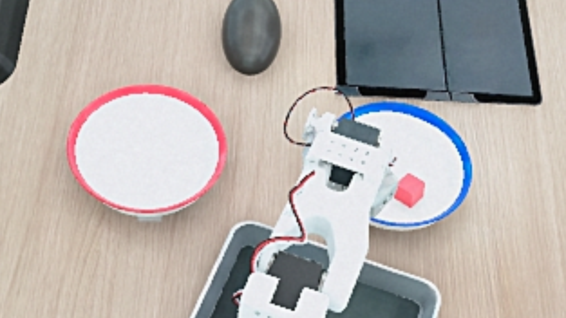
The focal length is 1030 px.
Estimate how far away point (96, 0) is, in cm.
106.3
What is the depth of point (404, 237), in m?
0.953
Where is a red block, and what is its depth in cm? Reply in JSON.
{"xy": [409, 187], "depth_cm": 95.2}
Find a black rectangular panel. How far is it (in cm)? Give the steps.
Pixel: (404, 26)
Edges: (334, 9), (529, 18)
Span in the image = sqrt((529 - 334)**2 + (18 - 9)**2) = 195 px
Real span ~ 21.3 cm
Distance from the camera = focal length * real span / span in the image = 1030 * 21.3 / 195 = 112.5 cm
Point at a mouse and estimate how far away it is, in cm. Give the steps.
Pixel: (250, 51)
Edges: (220, 31), (281, 31)
Span in the image = 281 - 220 = 61 px
Real span ~ 6.1 cm
Distance from the camera = focal length * real span / span in the image = 1030 * 6.1 / 61 = 103.0 cm
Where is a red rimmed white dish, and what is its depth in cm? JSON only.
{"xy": [165, 141], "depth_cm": 97.2}
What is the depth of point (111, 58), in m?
1.024
